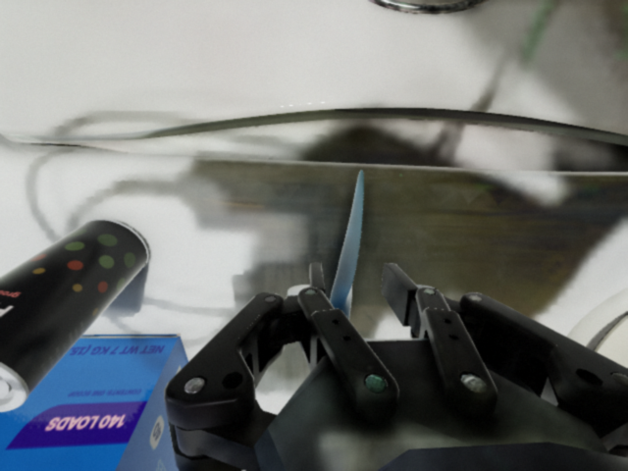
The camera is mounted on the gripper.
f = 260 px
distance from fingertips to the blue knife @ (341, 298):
2.1 cm
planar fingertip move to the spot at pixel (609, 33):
right by 16.1 cm, then up by 14.8 cm
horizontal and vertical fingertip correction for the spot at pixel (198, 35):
left by 8.9 cm, then up by 14.0 cm
